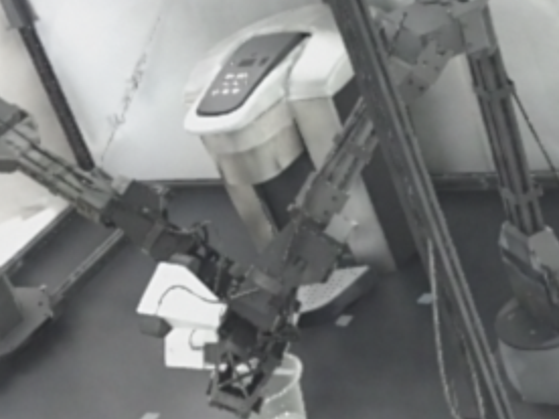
Need depth of the perforated drip tray located at 333,308 from the camera. Answer: Roughly 6.5 ft.
What is the distance between the camera and the surface at 175,191? Answer: Close to 8.1 ft.
is the surface at 408,11 behind the surface at 45,278 depth-wise Answer: no
What's the distance from my viewpoint to the surface at 359,189? Answer: 6.5 ft.
What's the camera depth reading for the surface at 19,276? Answer: About 8.0 ft from the camera.
What's the length of the vector from the surface at 408,11 to the surface at 19,276? Answer: 3.7 ft
